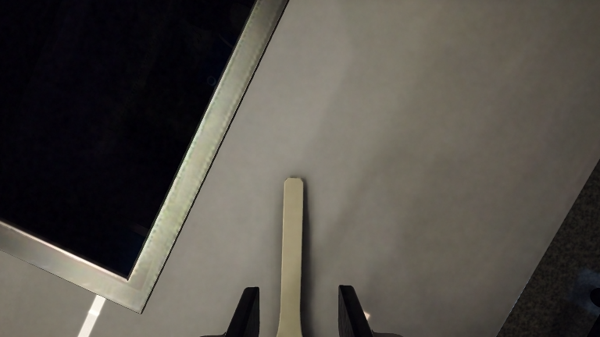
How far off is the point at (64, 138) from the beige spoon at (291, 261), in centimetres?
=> 56.0cm
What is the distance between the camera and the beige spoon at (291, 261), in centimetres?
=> 14.5cm
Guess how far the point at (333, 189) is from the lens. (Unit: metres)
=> 0.151m
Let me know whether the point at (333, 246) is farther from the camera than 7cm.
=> Yep
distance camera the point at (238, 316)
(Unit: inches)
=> 3.5in
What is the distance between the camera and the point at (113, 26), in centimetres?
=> 46.6cm
